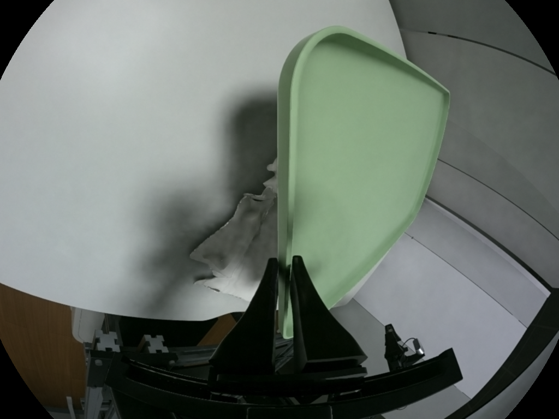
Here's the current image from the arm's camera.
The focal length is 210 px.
Prompt: Could you estimate how far the green tray at (380, 152) is from the camera? (in metres) Format: JSON
Response: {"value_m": 0.162}

Prompt: In the actual world, the spot at (466, 198) is how far from the green tray at (380, 152)? (in metres) Format: JSON
Response: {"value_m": 0.696}

Prompt: depth check: the spot at (144, 268) vs the spot at (380, 145), which is farther
Format: JSON
Response: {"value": "spot at (144, 268)"}

Prompt: depth of the spot at (466, 198)
(in metres) Format: JSON
Response: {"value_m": 0.549}

Prompt: What's the straight distance from the spot at (380, 145) over to the spot at (91, 187)? (in metres) Format: JSON
Response: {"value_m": 0.241}

Prompt: Figure out whether the spot at (154, 376) or the spot at (91, 187) is nearer the camera. Format: JSON
Response: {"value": "spot at (154, 376)"}

